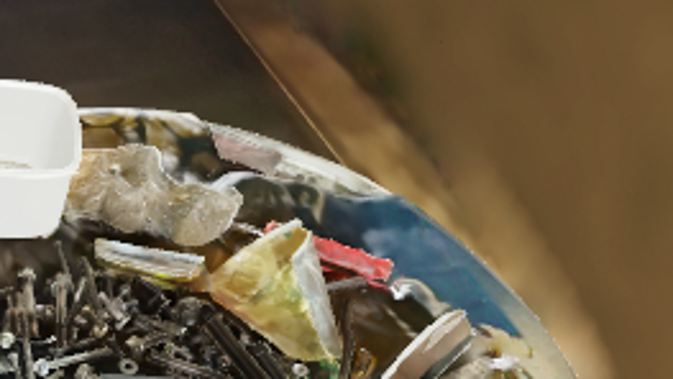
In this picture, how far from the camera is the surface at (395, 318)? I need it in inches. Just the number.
47.9
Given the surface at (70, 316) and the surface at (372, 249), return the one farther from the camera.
surface at (372, 249)
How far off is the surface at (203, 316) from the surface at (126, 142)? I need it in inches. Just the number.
7.8
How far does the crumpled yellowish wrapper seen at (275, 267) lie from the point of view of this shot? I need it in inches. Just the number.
46.5
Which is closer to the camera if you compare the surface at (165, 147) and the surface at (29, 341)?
surface at (29, 341)
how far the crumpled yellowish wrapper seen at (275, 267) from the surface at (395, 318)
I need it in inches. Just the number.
4.2
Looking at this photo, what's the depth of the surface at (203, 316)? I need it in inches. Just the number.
44.1
